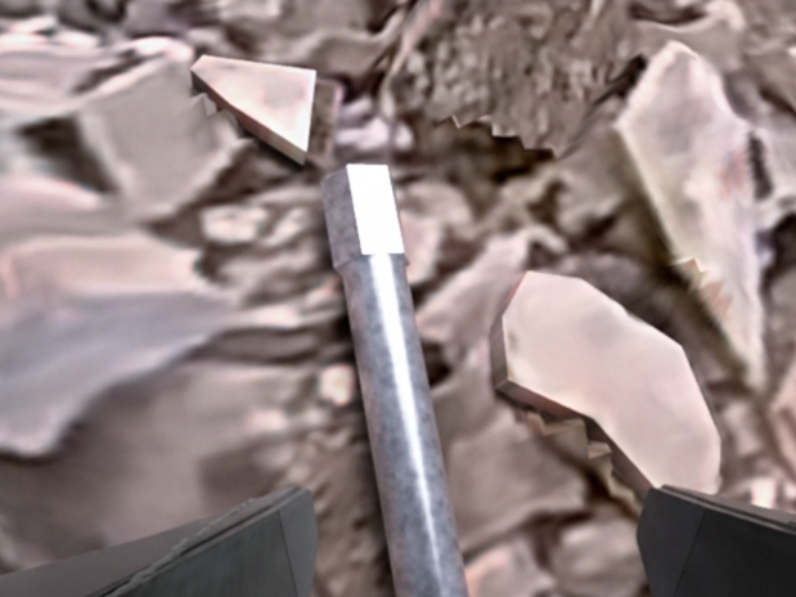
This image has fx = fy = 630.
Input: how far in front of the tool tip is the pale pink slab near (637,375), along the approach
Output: 6 centimetres
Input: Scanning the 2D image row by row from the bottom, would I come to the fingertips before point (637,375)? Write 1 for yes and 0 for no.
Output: 1
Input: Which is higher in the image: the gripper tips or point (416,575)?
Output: the gripper tips
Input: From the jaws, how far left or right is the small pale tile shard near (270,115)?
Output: left: 5 centimetres
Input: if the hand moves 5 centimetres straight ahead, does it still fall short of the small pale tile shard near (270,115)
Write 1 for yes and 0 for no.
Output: 1
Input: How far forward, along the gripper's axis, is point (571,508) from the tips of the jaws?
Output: 4 centimetres
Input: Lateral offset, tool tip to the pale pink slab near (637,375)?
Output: right: 4 centimetres
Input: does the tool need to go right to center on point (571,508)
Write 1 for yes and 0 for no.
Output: 1
